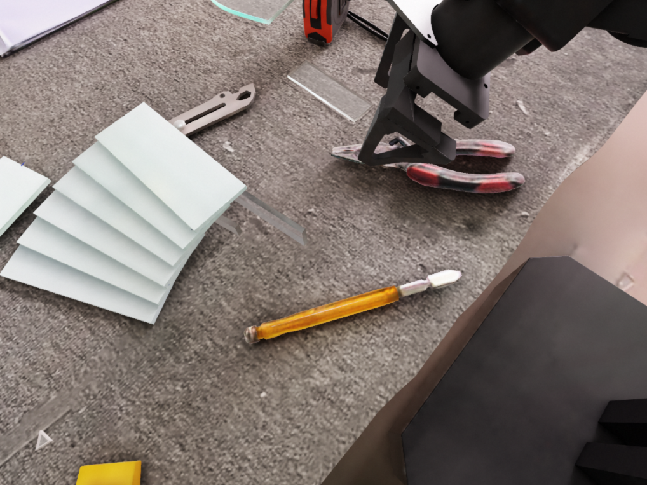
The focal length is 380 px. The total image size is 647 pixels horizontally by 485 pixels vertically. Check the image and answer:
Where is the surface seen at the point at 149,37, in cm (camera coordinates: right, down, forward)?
(-21.7, -25.6, 47.4)

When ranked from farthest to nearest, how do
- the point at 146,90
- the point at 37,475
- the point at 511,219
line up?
the point at 146,90
the point at 511,219
the point at 37,475

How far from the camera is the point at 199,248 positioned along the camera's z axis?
34.8 cm

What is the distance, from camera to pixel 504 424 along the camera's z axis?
2.370 ft

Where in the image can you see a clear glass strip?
(263, 213)

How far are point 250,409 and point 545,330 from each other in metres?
0.73

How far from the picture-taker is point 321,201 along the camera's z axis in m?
0.36

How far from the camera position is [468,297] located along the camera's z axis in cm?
31.9

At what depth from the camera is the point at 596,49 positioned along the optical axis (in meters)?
0.44

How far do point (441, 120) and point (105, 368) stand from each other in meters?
0.39

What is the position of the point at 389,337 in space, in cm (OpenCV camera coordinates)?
(5.3, 7.7, 30.8)

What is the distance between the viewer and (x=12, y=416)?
29.3cm

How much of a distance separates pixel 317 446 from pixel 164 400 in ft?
0.40

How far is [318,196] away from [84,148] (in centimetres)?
25.7

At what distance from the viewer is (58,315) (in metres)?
0.33

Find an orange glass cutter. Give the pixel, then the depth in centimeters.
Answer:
[321, 316], 30.3 centimeters

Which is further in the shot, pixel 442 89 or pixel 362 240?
pixel 362 240

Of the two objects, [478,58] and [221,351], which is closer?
[478,58]

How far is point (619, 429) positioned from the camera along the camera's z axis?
678 mm
